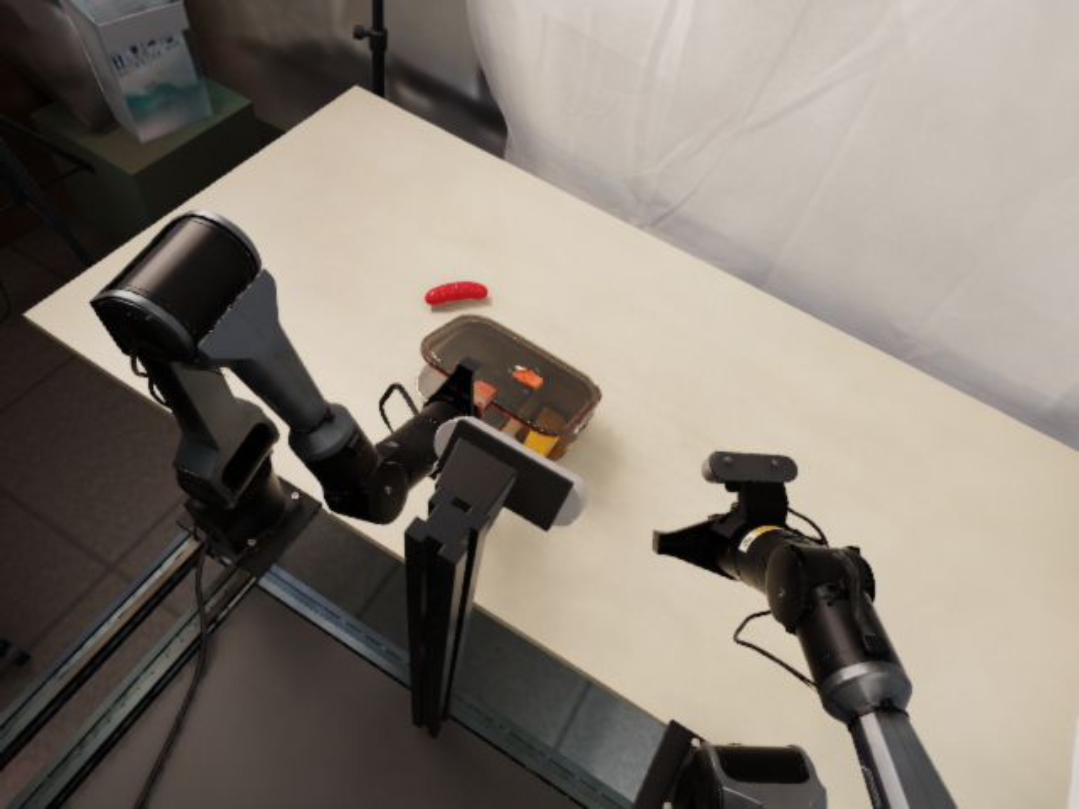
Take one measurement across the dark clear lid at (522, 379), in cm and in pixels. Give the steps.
Actual size ≈ 22.8 cm
Opposite edges: (438, 327), (585, 419)
Apparent size = √((585 − 438)² + (419 − 327)²) = 173 px
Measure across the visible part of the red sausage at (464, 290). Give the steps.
Actual size ≈ 9.4 cm
Opposite edges: (425, 295), (487, 288)
Apparent size = √((487 − 425)² + (295 − 288)²) = 62 px
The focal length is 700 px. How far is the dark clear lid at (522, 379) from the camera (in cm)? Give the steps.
Depth = focal length × actual size ÷ apparent size = 700 × 22.8 ÷ 173 = 92.3 cm
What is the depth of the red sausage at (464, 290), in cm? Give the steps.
Depth = focal length × actual size ÷ apparent size = 700 × 9.4 ÷ 62 = 106.1 cm
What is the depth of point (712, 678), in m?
0.81
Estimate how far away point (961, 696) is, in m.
0.85
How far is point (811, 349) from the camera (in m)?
1.13
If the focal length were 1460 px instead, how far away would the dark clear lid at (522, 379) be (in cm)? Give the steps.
Depth = focal length × actual size ÷ apparent size = 1460 × 22.8 ÷ 173 = 192.4 cm
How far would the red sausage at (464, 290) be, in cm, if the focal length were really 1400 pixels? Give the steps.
Depth = focal length × actual size ÷ apparent size = 1400 × 9.4 ÷ 62 = 212.3 cm
